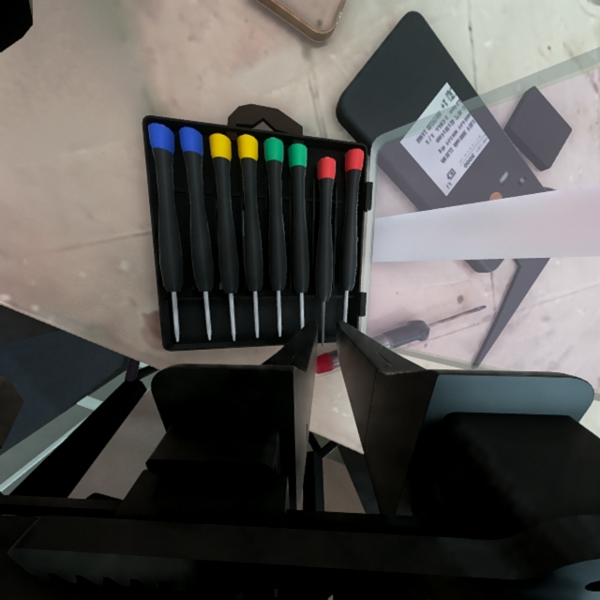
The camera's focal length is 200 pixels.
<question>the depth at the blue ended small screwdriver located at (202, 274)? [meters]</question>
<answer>0.107m.</answer>
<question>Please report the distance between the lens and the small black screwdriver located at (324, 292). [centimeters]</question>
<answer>11.8cm.</answer>
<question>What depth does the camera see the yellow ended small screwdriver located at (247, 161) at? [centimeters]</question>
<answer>10.4cm.</answer>
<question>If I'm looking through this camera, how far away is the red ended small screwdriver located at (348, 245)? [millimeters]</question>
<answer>119mm.</answer>
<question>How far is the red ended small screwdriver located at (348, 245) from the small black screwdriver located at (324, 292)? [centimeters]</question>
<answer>3.2cm.</answer>
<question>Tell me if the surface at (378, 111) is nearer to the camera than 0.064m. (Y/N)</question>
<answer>N.</answer>
